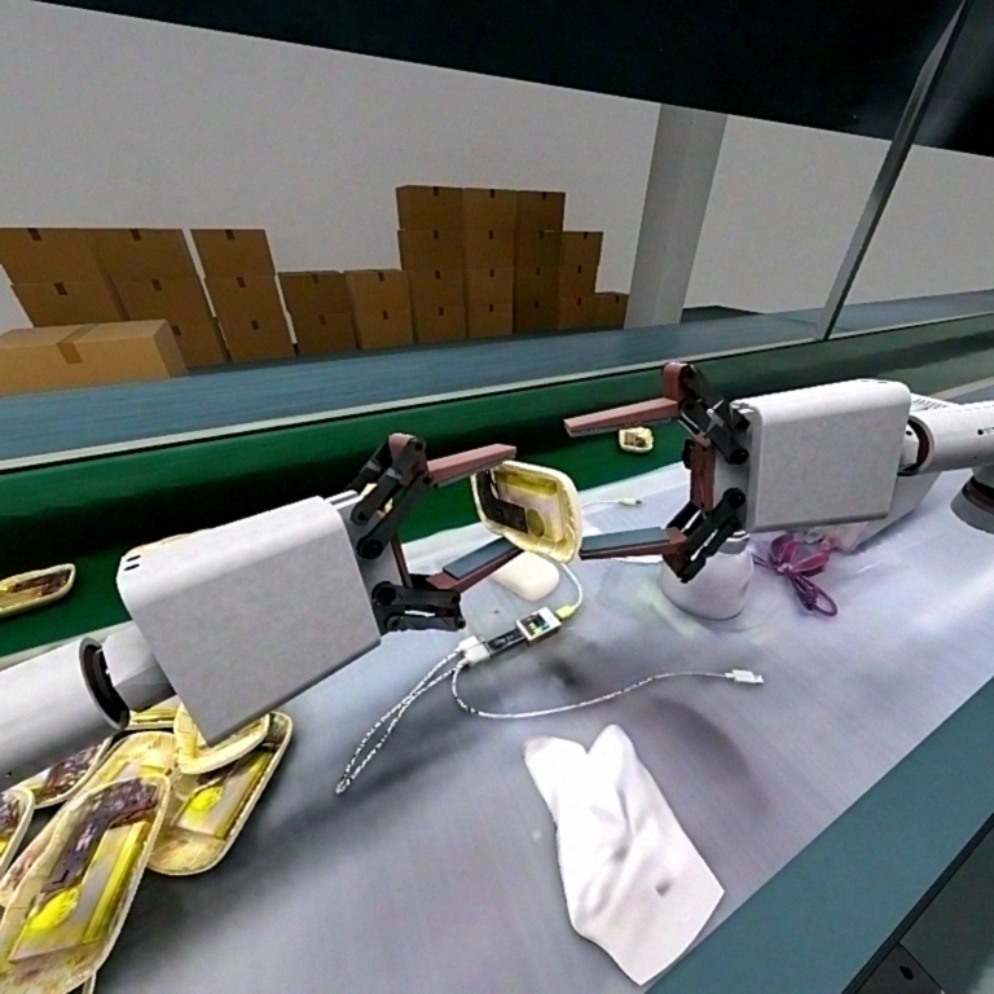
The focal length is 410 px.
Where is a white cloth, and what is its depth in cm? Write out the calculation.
Location: (611, 849)
Edges: (560, 876), (670, 808)
Apparent span = sqrt((670 - 560)^2 + (876 - 808)^2) = 129 px
True span: about 8.8 cm
Depth = focal length * true span / apparent span = 410 * 8.8 / 129 = 28.0 cm
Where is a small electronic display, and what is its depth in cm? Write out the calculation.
Location: (478, 651)
Edges: (463, 656), (557, 619)
Apparent span = sqrt((557 - 463)^2 + (656 - 619)^2) = 101 px
True span: about 9.9 cm
Depth = focal length * true span / apparent span = 410 * 9.9 / 101 = 40.2 cm
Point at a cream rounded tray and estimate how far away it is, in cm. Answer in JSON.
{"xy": [518, 496], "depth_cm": 26.1}
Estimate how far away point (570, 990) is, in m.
0.22
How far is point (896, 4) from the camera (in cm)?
100.3
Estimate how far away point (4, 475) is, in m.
0.68
